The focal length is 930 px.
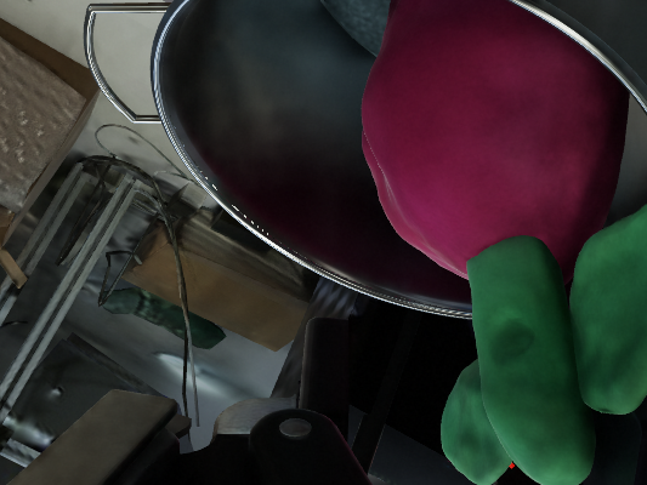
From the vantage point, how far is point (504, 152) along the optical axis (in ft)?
0.494

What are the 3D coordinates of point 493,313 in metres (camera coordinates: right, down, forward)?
(0.028, 0.012, 0.156)

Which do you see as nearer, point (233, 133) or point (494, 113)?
point (494, 113)

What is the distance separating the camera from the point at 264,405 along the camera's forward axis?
13.8cm

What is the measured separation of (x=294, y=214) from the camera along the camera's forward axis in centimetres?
20.5

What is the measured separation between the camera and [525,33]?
14.7 centimetres

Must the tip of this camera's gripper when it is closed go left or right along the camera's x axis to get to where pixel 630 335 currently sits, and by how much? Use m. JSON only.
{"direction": "right", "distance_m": 0.021}

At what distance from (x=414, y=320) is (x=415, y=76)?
1372mm

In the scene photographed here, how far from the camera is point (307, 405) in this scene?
0.133 metres

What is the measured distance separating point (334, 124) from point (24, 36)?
4.893ft

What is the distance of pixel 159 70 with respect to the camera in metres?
0.166

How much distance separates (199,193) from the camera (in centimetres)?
180.0

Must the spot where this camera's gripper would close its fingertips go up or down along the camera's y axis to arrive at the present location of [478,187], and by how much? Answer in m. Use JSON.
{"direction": "up", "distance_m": 0.032}

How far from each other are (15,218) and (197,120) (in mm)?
1417

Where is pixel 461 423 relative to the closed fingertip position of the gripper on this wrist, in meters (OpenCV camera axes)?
(0.004, 0.013, 0.014)

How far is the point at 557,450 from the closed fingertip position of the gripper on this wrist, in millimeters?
31

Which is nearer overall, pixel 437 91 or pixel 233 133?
pixel 437 91

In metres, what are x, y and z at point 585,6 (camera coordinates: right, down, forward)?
(0.037, -0.033, 0.131)

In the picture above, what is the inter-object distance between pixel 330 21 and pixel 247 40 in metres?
0.033

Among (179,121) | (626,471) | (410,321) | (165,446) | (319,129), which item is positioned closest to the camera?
(165,446)

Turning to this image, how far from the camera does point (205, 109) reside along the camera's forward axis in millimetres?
188

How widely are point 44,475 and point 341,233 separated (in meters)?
0.115

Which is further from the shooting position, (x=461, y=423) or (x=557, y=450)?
(x=461, y=423)

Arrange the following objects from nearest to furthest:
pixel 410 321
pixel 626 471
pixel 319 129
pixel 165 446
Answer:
pixel 165 446 → pixel 626 471 → pixel 319 129 → pixel 410 321

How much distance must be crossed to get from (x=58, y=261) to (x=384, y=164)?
1.618 meters

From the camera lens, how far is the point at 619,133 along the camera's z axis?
15.7 centimetres

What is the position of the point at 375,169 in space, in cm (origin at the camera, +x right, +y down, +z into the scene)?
(1.0, -1.4, 18.3)
